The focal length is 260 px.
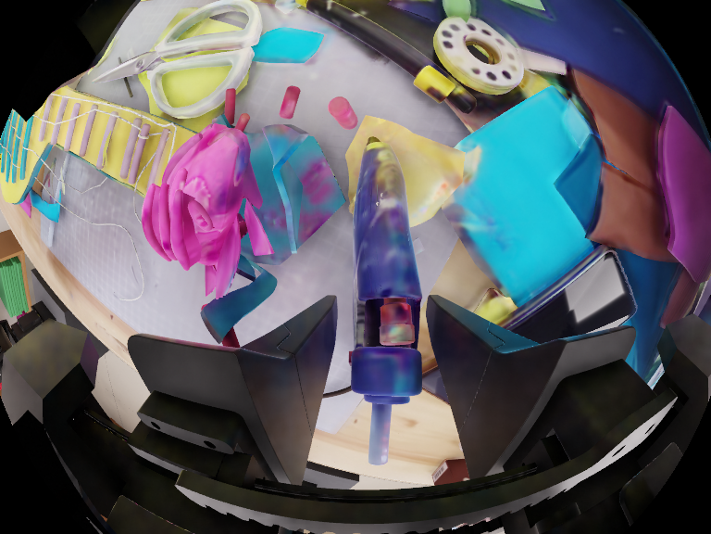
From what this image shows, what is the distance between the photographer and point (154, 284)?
0.550 ft

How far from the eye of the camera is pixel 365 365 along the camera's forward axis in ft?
0.241

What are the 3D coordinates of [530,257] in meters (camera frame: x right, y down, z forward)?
(0.101, -0.006, 0.127)

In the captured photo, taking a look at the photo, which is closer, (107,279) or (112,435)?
(112,435)

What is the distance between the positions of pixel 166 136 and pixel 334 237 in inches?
4.92

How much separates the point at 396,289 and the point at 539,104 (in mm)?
127

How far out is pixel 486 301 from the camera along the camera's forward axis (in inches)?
6.15

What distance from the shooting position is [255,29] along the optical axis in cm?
10.2

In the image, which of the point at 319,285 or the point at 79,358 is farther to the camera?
the point at 319,285

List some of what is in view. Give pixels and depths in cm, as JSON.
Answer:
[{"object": "round tape spool", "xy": [497, 77], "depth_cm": 9.8}, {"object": "white handled scissors", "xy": [206, 44], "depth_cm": 10.1}, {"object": "black utility knife", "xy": [343, 17], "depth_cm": 10.2}, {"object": "blue hot glue gun", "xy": [376, 250], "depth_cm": 8.6}, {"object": "pale pink strip", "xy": [531, 58], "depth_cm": 9.1}]

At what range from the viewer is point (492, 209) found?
0.395 feet

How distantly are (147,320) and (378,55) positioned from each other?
272mm

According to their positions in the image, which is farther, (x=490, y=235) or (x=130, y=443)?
(x=490, y=235)

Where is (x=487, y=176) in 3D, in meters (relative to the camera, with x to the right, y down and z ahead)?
(0.067, -0.046, 0.115)

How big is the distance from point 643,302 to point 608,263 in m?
0.088

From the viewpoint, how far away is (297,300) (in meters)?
0.166

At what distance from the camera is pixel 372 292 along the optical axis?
0.084 metres

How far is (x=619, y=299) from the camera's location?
10.6 cm
